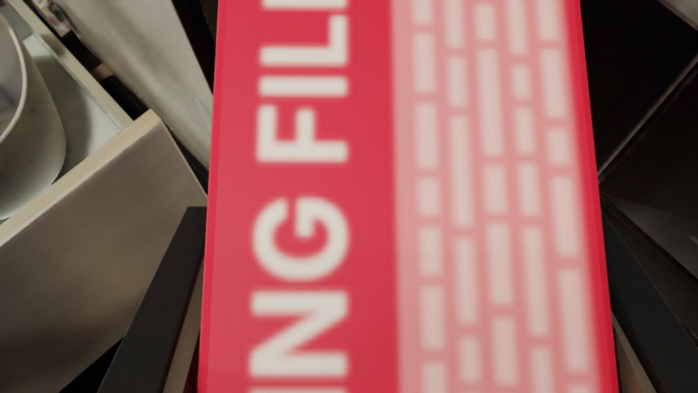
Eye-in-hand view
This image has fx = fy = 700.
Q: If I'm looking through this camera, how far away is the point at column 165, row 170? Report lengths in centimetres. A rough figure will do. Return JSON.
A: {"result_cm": 70}
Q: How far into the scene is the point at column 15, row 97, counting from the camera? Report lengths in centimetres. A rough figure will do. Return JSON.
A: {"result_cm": 101}
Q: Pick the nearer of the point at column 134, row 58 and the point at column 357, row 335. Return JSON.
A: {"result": "point at column 357, row 335"}
